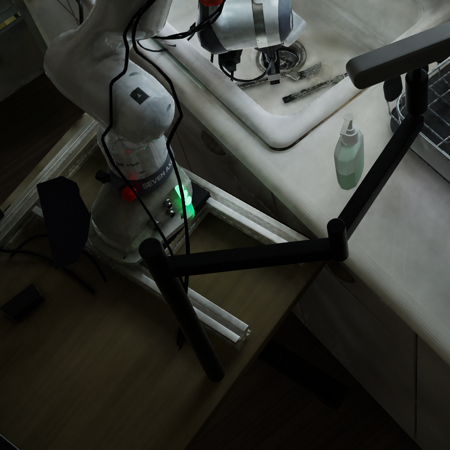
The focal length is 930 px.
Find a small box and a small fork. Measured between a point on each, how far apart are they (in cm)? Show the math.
Small box: at (16, 308), depth ≈ 174.0 cm
Small fork: at (312, 88), depth ≈ 201.3 cm
Difference in the image plane ≈ 73.8 cm
Depth difference = 201.3 − 174.0 = 27.3 cm
Total distance = √(difference in the image plane² + depth difference²) = √(73.8² + 27.3²) = 78.7 cm
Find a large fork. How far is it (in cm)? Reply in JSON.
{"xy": [297, 75], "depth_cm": 205.3}
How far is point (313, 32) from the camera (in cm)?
210.8
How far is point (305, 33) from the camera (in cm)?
211.2
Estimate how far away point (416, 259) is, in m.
1.582
